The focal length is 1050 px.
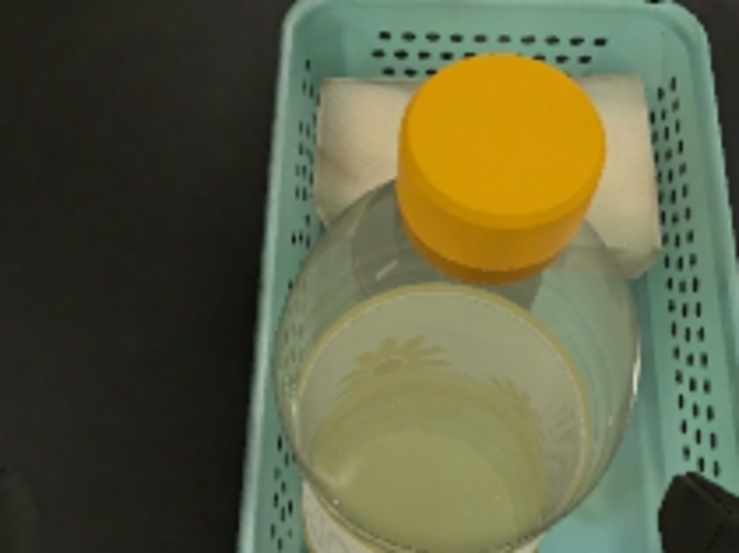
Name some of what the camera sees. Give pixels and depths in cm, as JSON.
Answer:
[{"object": "orange-yellow bottle cap", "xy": [497, 142], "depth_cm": 16.3}, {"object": "large clear bottle", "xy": [424, 389], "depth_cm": 19.8}]

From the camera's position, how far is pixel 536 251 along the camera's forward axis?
16.8 cm

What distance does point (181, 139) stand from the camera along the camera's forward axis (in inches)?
19.14

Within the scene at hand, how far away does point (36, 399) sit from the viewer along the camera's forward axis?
428 millimetres

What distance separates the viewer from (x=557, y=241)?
0.551 ft

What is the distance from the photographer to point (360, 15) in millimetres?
454

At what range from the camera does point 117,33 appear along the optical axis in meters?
0.51

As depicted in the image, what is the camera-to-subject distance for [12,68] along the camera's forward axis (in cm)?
50.3

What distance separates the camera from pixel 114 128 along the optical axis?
0.49 m

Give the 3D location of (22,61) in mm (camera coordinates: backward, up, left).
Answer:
(-505, 103, 166)

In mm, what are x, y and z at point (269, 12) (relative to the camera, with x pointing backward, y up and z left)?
(-520, 129, 49)
